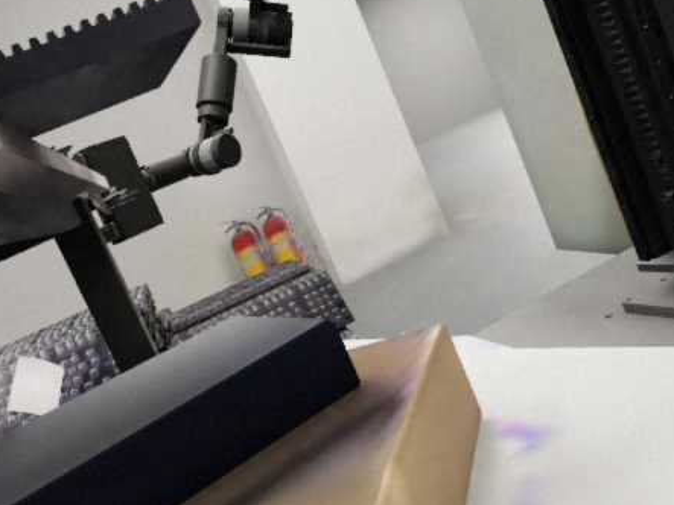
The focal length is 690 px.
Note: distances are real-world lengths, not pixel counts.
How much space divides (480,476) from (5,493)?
0.107 m

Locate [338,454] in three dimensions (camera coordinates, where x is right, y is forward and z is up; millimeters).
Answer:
(0, 137, -40)

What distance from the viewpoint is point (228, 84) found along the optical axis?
1222 millimetres

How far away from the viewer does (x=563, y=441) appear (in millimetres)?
168

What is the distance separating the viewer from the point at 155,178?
1.122 m

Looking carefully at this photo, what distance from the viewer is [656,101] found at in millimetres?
852

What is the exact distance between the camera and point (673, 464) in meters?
0.146

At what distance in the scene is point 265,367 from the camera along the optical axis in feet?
0.510

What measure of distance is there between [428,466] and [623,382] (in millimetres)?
70

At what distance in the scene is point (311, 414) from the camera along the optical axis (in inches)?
6.33

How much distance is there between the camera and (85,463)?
0.133 meters

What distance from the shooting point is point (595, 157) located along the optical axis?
2.093 metres

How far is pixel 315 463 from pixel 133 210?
0.997 metres

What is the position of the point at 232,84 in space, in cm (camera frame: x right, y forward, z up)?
(-19.2, 122.9, 30.1)

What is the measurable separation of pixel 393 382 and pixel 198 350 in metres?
0.059

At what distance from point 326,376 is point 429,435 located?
0.028m

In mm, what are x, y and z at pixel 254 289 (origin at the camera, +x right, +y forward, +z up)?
(-203, 1655, -91)
